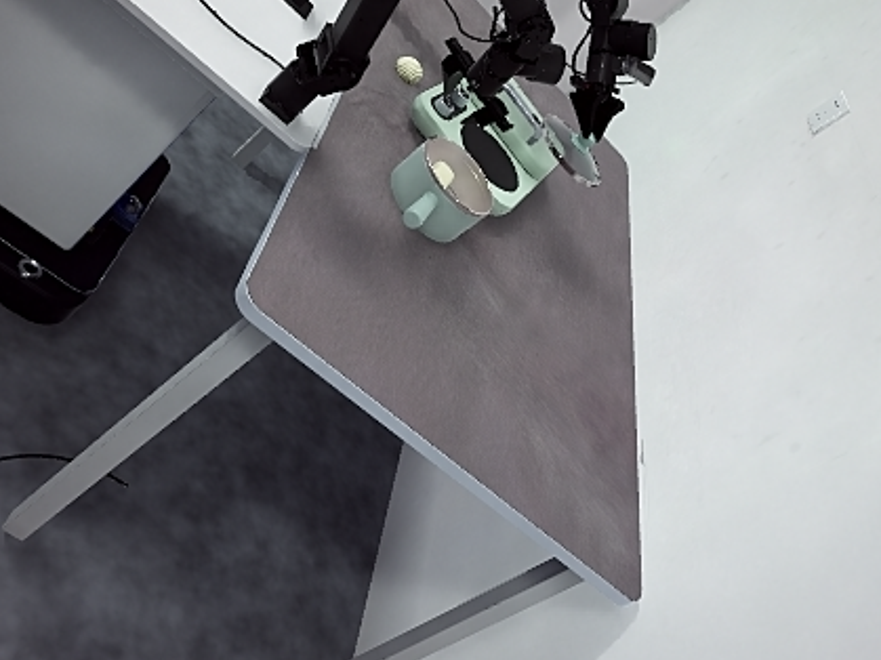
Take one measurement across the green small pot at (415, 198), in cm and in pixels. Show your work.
Physical size ≈ 15.1 cm
Opposite edges: (412, 153), (466, 230)
Size in pixels = √((466 − 412)² + (230 − 153)²) = 94 px
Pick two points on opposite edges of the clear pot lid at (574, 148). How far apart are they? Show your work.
Physical size ≈ 15.3 cm
Opposite edges: (548, 115), (601, 180)
Size in pixels = √((601 − 548)² + (180 − 115)²) = 84 px
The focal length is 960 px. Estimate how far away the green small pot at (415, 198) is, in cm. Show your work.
Distance from the camera = focal length × physical size / size in pixels = 960 × 15.1 / 94 = 154.2 cm
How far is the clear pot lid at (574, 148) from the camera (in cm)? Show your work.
Distance from the camera = focal length × physical size / size in pixels = 960 × 15.3 / 84 = 174.9 cm
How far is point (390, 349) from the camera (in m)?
1.335
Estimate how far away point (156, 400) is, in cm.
136.1
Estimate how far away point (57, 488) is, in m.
1.505
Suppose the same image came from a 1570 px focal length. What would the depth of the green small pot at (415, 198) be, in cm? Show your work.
Distance from the camera = focal length × physical size / size in pixels = 1570 × 15.1 / 94 = 252.2 cm
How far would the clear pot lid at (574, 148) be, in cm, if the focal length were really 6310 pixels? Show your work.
Distance from the camera = focal length × physical size / size in pixels = 6310 × 15.3 / 84 = 1149.3 cm
